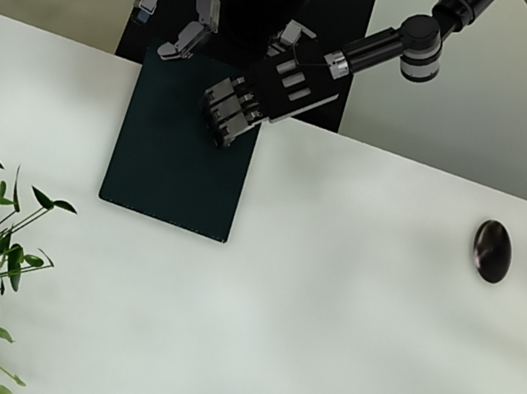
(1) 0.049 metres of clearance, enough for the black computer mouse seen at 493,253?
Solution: No
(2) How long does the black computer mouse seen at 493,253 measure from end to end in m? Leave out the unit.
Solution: 0.12
